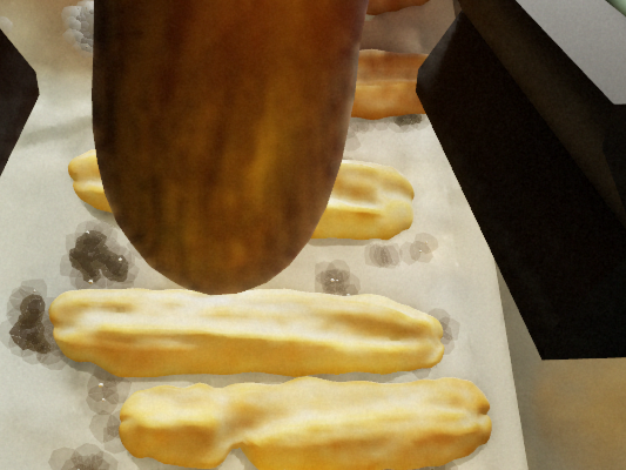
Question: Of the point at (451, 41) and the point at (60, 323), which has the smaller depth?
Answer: point at (451, 41)

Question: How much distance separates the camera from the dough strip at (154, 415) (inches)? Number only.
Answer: 20.1

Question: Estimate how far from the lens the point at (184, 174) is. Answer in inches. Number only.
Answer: 3.0

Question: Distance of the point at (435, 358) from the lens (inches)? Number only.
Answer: 23.6

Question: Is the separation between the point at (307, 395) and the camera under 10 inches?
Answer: no

